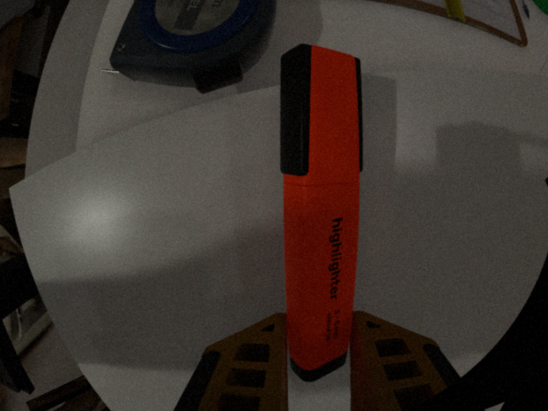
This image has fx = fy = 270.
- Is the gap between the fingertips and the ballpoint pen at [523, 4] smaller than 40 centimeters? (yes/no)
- yes
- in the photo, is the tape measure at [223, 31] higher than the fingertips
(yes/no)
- Yes.
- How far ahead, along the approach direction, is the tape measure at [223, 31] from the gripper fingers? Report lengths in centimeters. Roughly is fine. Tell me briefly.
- To be level with the tape measure at [223, 31], the gripper must still advance 5 centimeters.
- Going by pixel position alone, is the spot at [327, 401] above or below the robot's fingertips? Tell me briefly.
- In the shot, the spot at [327, 401] is below the robot's fingertips.
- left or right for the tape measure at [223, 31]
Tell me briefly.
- From the hand's current position, the tape measure at [223, 31] is to the left.
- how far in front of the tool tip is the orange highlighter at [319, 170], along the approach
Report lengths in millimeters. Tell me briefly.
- The approach depth from the fingertips to the orange highlighter at [319, 170] is about 6 millimeters.
